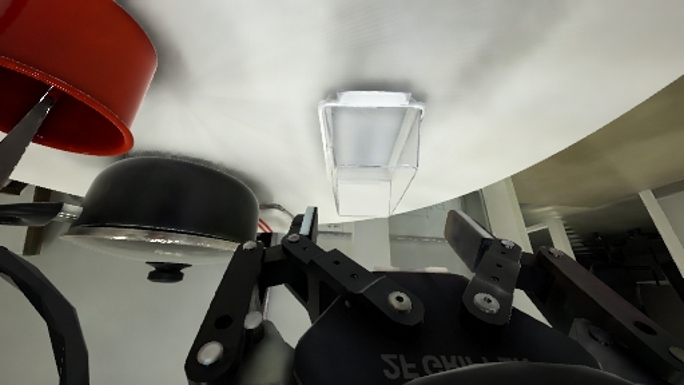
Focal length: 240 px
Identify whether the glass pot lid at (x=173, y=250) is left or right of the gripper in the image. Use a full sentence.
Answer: Horizontally, the glass pot lid at (x=173, y=250) is offset from the gripper to the left.
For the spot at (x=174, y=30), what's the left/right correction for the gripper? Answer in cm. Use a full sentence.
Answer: In the left-right direction, the spot at (x=174, y=30) is displaced from the claw by 14.9 centimetres left.
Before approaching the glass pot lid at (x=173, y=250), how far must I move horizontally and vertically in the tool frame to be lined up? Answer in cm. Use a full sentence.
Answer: The sideways and vertical offset from the gripper's axis to the glass pot lid at (x=173, y=250) is 23.7 centimetres left and 10.4 centimetres down.
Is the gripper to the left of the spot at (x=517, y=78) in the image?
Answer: Yes
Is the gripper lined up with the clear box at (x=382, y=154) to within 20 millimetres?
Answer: No
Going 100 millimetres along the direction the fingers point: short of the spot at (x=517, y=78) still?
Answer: No
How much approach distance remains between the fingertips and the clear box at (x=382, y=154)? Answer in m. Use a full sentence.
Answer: Looking down the gripper's axis, the fingertips are behind the clear box at (x=382, y=154) by 0.048 metres.
